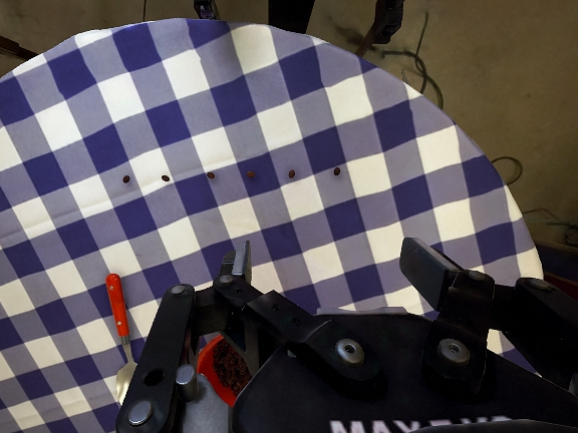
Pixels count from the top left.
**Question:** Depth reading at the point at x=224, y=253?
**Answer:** About 13.3 inches.

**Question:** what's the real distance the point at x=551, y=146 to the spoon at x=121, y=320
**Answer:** I get 57.8 inches.

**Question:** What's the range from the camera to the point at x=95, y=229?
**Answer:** The depth is 12.5 inches.

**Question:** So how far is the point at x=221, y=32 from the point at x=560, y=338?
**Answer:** It comes to 13.4 inches.

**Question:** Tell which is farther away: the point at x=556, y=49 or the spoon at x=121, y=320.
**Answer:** The point at x=556, y=49 is the farther one.

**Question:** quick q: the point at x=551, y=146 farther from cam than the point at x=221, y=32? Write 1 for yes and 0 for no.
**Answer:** 1

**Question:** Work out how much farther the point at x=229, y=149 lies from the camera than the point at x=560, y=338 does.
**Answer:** Depth difference is 8.4 inches.

